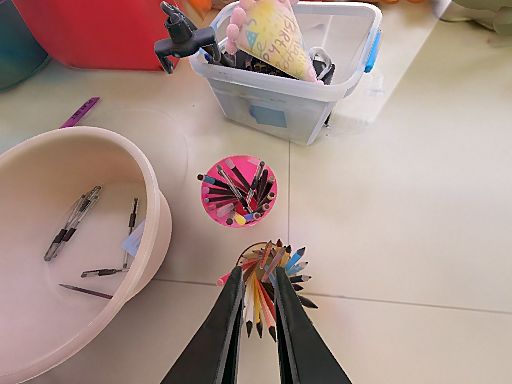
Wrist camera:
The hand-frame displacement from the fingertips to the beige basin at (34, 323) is 37 cm to the left, 24 cm down and 7 cm forward.
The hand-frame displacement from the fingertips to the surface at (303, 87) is 7 cm to the right, 9 cm up and 25 cm forward.
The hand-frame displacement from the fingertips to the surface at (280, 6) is 3 cm to the right, 21 cm up and 35 cm forward.
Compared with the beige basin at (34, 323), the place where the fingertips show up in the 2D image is higher.
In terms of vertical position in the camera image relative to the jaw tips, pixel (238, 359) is further down.
